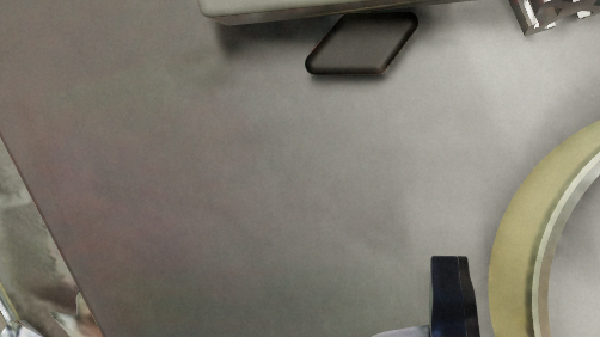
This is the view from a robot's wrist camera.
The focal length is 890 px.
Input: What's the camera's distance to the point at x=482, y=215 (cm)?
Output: 19.7 cm.
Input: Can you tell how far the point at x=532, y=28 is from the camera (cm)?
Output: 18.5 cm.
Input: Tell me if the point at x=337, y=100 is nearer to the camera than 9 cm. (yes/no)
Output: No.
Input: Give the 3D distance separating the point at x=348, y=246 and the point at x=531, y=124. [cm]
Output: 4.9 cm.
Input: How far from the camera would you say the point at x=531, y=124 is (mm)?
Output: 194 mm.
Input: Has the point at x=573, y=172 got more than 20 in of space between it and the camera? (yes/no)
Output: No.
